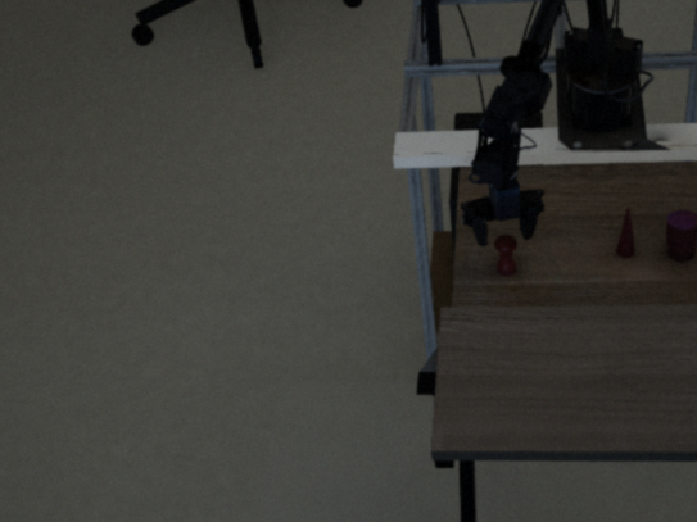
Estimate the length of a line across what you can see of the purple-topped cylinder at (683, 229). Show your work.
Physical size: about 5.2 cm
Opposite edges: (683, 210), (683, 252)
Apparent size = 252 - 210 = 42 px
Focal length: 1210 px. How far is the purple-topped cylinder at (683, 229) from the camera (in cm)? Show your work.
Depth = focal length * physical size / apparent size = 1210 * 5.2 / 42 = 149.8 cm
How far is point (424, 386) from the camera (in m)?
1.274
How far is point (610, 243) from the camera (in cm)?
156.9
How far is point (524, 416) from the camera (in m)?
1.216
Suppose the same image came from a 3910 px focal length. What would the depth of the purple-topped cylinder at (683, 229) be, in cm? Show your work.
Depth = focal length * physical size / apparent size = 3910 * 5.2 / 42 = 484.1 cm
